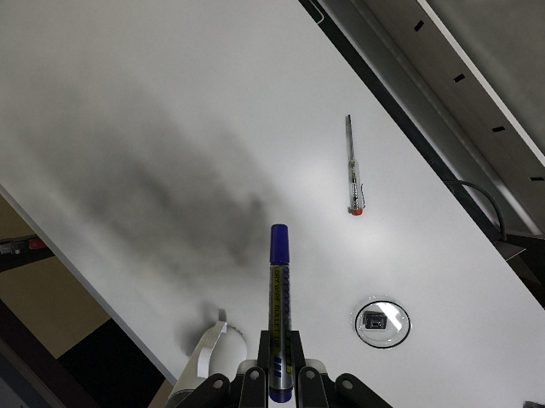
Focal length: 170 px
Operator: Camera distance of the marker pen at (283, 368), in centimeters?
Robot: 12.1 cm
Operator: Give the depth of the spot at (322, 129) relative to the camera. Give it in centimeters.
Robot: 24.0 cm
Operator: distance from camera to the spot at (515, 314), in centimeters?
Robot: 24.6 cm
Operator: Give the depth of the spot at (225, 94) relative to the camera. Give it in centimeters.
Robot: 24.7 cm
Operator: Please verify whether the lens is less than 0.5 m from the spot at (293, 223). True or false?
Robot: true
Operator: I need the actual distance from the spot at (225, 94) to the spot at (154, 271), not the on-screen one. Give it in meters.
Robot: 0.314 m
